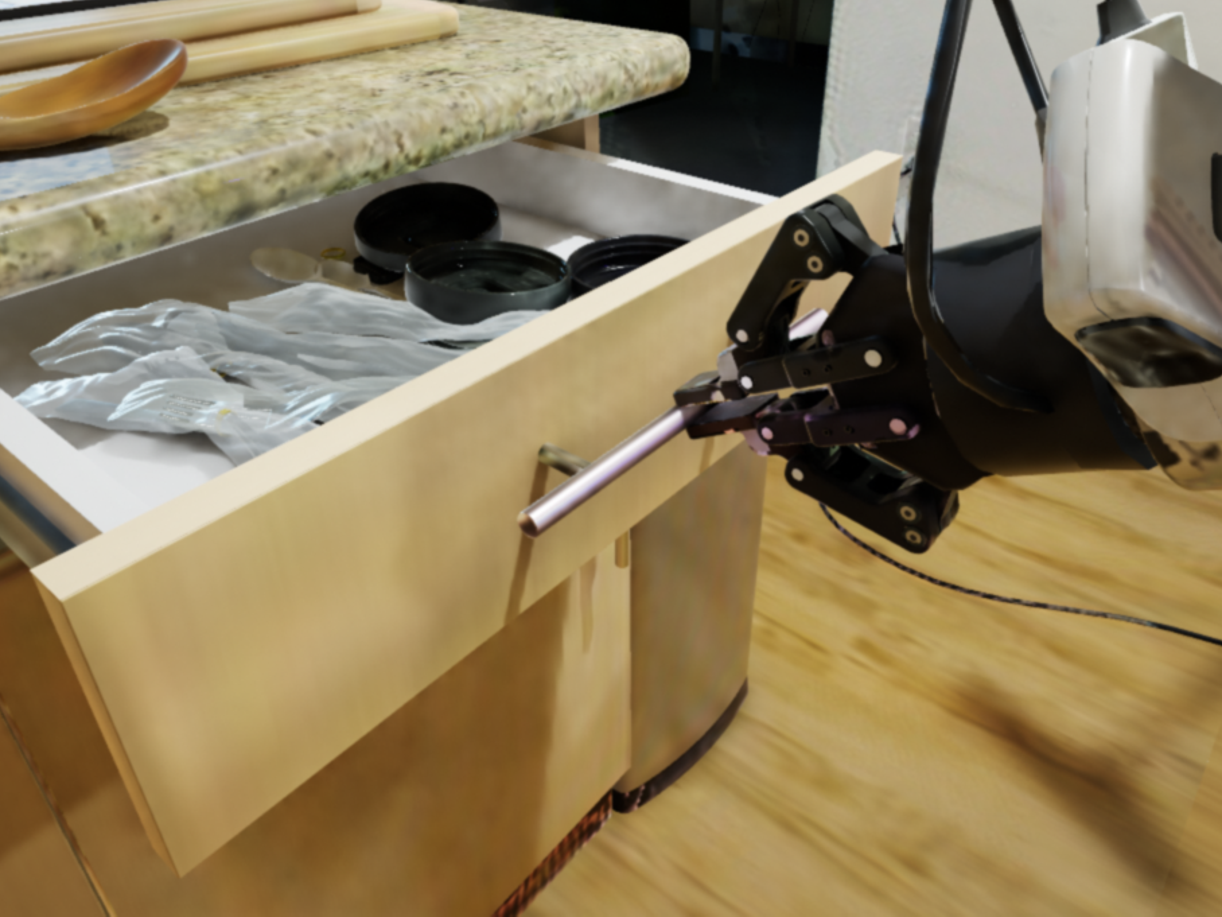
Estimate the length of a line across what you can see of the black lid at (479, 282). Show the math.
Physical size ≈ 9.1 cm
Endpoints: (405, 282), (570, 282)
Apparent size = 570 - 405 = 165 px
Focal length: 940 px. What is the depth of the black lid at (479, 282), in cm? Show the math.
Distance from the camera = focal length * physical size / apparent size = 940 * 9.1 / 165 = 51.8 cm
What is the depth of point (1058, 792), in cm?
110.1
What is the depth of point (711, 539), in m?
0.965
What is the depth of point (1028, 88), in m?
0.263
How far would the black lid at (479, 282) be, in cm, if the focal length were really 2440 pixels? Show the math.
Distance from the camera = focal length * physical size / apparent size = 2440 * 9.1 / 165 = 134.6 cm
